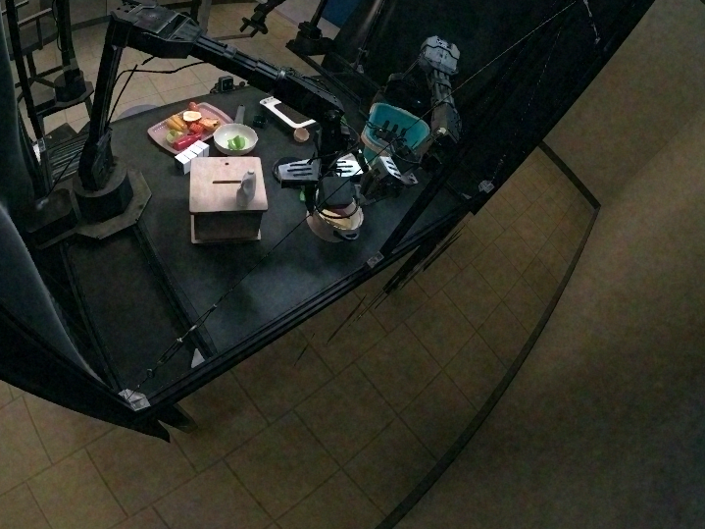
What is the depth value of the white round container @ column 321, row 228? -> About 67.9 cm.
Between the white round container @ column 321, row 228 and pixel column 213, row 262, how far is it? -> I'd say 23.0 cm.
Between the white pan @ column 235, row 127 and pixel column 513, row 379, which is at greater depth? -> Pixel column 513, row 379 lies farther out.
